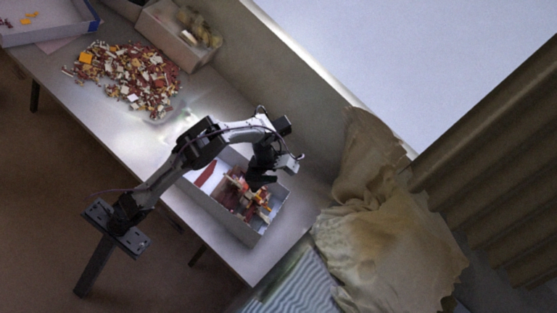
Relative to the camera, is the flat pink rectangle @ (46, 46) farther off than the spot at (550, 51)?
yes
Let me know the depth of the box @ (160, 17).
Depth: 2.26 meters.
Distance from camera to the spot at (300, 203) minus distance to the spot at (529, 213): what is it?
Roughly 0.29 meters farther from the camera.
